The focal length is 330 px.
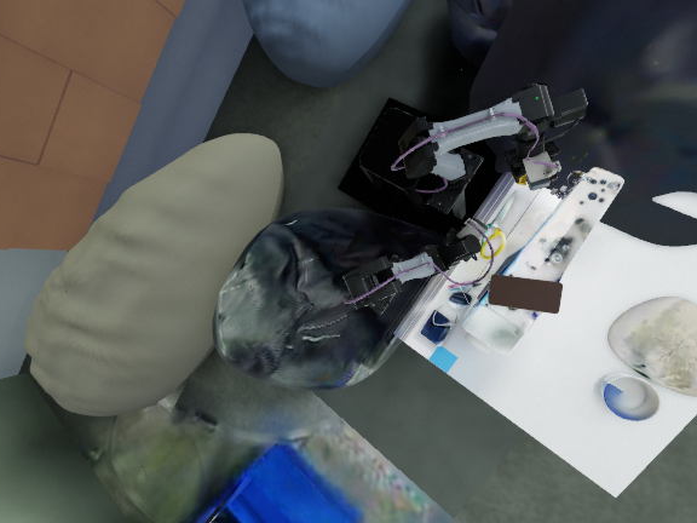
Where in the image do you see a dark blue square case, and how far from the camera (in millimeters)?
(439, 332), 1132 millimeters

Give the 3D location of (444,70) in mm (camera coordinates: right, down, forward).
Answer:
(531, -1075, 1884)

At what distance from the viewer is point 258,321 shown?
5.211 ft

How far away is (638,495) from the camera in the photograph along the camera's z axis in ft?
5.16

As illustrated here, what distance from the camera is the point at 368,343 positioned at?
4.684 ft

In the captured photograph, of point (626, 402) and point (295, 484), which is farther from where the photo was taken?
point (295, 484)

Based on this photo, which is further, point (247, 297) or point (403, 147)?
point (247, 297)

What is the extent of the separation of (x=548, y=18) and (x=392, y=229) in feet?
2.88

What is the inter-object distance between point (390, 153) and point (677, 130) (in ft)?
3.01

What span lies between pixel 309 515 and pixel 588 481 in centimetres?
145.7

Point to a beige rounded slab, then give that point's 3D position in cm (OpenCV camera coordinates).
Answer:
(656, 327), at (81.4, 17.6, 92.4)

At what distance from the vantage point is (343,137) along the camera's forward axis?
6.844ft

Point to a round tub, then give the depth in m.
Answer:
(640, 400), 0.962 m

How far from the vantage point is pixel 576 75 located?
101.0 cm

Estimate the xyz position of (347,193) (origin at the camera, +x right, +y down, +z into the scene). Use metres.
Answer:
(-0.016, -0.430, 2.067)

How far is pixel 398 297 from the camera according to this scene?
137.6cm

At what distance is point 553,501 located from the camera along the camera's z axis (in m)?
1.68

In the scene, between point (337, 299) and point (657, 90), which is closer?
point (657, 90)

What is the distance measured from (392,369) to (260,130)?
1842 mm

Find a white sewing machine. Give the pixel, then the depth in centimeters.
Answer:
[547,237], 84.5 centimeters

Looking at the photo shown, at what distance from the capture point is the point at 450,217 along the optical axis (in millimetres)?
1859
